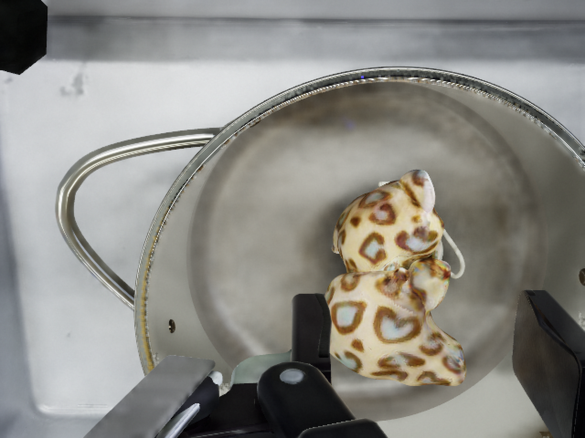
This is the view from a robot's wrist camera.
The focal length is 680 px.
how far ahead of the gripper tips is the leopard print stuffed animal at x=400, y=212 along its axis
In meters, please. 0.037 m.
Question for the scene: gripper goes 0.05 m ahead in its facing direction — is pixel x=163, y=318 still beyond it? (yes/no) No.
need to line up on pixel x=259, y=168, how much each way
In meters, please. 0.042 m left, 0.024 m up.
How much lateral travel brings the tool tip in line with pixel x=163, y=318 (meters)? 0.067 m left.
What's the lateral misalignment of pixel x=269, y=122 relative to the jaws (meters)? 0.039 m left.
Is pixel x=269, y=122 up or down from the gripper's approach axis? Up.
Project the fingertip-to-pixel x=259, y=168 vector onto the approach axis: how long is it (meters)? 0.068 m.
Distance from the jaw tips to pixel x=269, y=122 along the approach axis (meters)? 0.066 m.
